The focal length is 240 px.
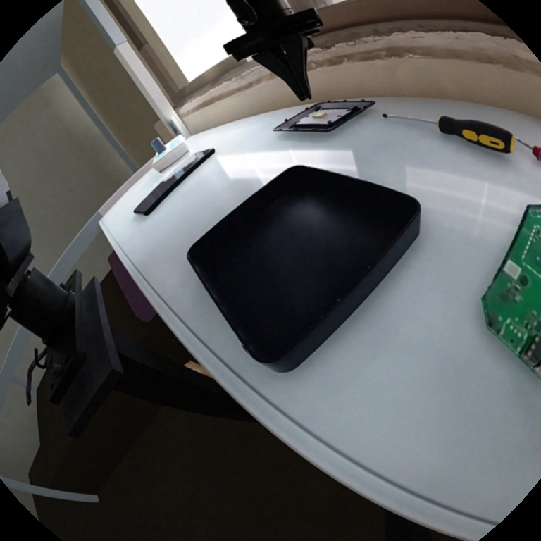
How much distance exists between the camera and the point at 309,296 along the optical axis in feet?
0.37

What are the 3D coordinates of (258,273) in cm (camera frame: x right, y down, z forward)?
(-0.7, 0.2, 13.9)

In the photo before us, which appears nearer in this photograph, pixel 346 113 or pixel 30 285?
pixel 30 285

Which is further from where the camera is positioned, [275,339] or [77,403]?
[77,403]

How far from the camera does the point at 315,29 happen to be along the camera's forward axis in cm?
15.6

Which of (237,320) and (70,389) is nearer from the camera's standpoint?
(237,320)

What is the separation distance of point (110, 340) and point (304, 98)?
0.33 meters

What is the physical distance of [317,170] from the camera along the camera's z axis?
0.15m

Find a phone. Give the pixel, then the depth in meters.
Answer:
(160, 194), 0.321 meters

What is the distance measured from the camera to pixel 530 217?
0.07 meters

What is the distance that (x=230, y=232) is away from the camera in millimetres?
171

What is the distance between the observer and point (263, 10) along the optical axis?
4.86 inches

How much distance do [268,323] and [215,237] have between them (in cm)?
8.2

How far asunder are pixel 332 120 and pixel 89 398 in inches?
14.97

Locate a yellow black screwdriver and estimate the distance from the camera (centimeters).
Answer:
[472,132], 11.6 centimeters

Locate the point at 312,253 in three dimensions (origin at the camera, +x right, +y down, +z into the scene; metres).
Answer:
(0.023, -0.009, 0.130)

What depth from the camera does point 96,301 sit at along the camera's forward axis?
0.23 m

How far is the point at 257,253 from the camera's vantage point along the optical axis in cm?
15.0

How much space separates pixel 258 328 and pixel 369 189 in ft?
0.33
